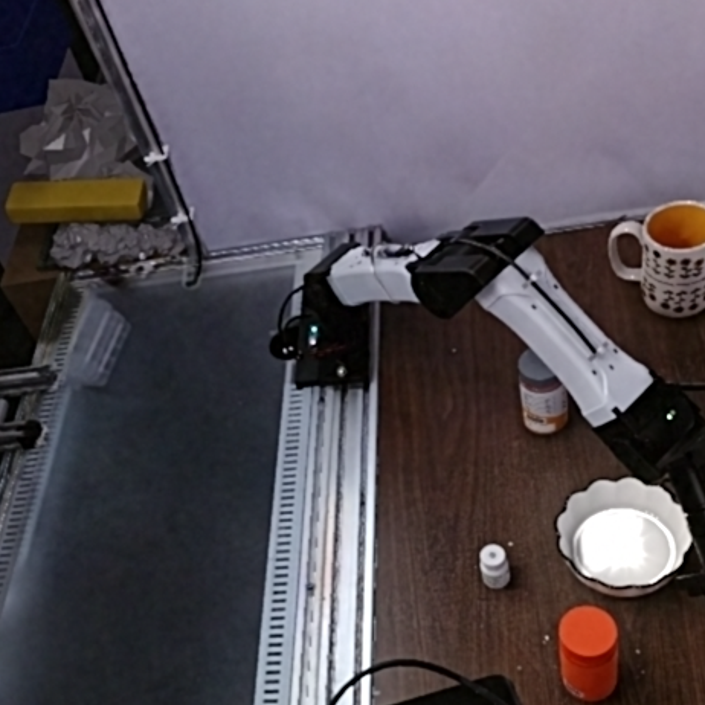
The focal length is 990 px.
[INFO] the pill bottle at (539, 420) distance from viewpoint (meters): 1.19
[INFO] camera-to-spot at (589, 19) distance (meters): 1.30
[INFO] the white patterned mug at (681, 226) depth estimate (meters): 1.29
